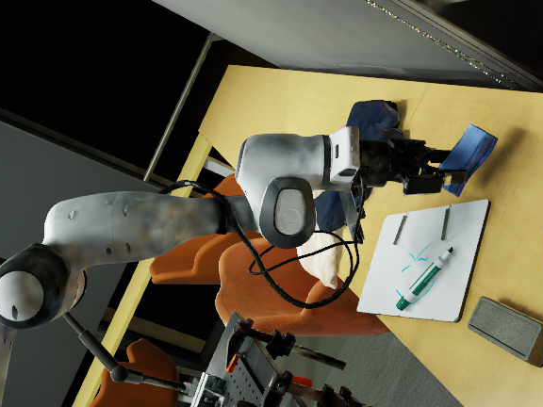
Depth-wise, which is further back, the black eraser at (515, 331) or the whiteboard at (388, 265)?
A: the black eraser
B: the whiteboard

B

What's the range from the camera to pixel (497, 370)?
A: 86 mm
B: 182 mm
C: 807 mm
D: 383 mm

C

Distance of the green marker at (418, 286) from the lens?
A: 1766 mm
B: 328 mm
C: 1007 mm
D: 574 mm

C

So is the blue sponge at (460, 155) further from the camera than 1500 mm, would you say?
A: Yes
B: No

B

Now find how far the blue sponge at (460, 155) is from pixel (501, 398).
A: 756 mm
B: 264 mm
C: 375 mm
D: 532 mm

C

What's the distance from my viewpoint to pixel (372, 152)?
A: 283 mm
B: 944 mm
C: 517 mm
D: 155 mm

B

